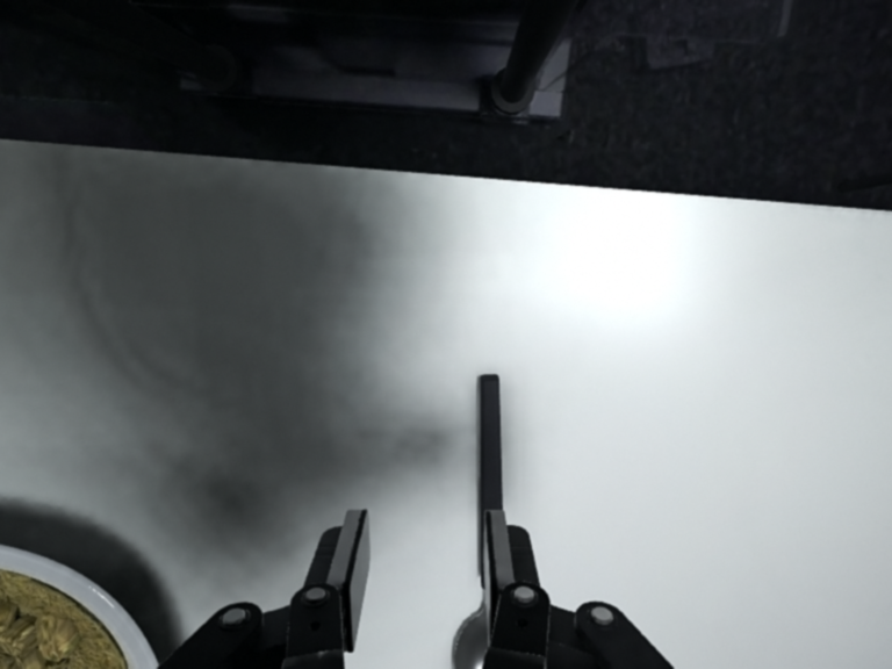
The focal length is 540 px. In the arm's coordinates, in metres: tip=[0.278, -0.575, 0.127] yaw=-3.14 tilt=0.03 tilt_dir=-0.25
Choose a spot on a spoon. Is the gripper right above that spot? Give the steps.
Spoon: pixel (494, 466)
Going straight down, the gripper lands at: (440, 424)
Gap right in the image ≈ 0.027 m
Gap up in the image ≈ -0.017 m
Image right, in the arm's axes = (cos(yaw), sin(yaw)) = (cos(-3.14), sin(-3.14)) = (-1.000, -0.002)
Image up, in the arm's axes = (-sin(yaw), cos(yaw)) = (0.002, -1.000)
Move = gap right * image right + gap up * image up = 0.027 * (-1.000, -0.002) + (-0.017) * (0.002, -1.000) = (-0.027, 0.017) m
Goal = tip + move = (0.278, -0.575) + (-0.027, 0.017) = (0.251, -0.558) m
Distance to move = sqrt((-0.027)^2 + 0.017^2) = 0.032 m
Lined up (within 0.02 m)? 0.032 >= 0.02, so no
